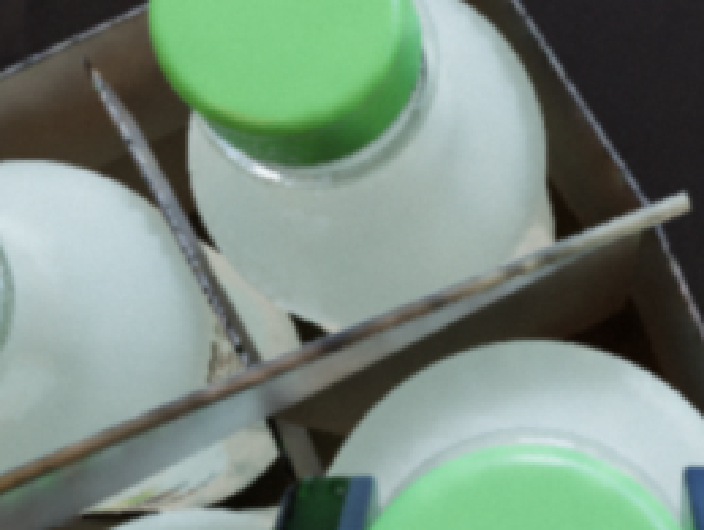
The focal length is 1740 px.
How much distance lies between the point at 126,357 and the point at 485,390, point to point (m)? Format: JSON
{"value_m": 0.065}

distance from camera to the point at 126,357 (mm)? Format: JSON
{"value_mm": 226}

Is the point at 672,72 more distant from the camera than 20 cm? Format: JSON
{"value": true}

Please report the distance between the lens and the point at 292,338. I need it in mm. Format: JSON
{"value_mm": 317}

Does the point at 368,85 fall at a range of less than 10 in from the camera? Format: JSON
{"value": true}

